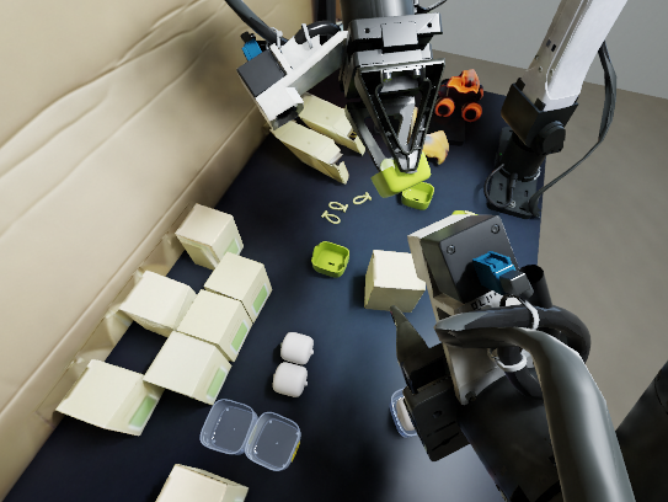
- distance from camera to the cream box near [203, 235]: 45.6 centimeters
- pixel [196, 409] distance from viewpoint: 41.0 centimeters
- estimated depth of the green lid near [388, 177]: 27.6 centimeters
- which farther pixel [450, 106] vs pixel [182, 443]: pixel [450, 106]
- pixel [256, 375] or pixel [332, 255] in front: pixel [256, 375]
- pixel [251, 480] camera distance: 37.2 centimeters
